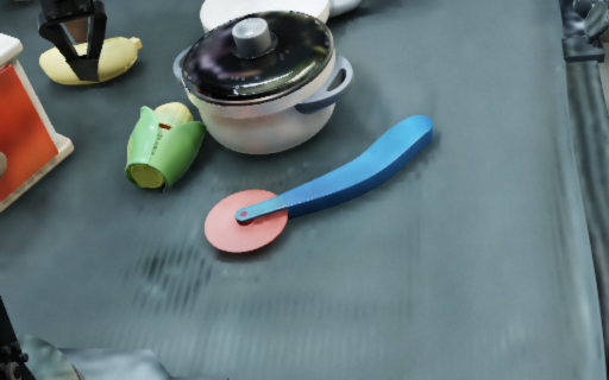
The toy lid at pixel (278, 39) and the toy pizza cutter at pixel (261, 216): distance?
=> Looks like 0.138 m.
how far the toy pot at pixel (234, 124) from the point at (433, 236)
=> About 0.169 m, straight-line.
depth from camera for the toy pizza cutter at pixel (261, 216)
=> About 0.583 m from the camera.
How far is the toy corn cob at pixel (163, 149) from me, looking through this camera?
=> Close to 0.621 m.
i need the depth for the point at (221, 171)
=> About 0.638 m from the camera.
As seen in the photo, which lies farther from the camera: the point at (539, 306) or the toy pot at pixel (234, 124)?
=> the toy pot at pixel (234, 124)
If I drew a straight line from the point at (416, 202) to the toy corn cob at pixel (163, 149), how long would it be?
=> ~0.190 m
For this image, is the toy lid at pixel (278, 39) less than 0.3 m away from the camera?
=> no
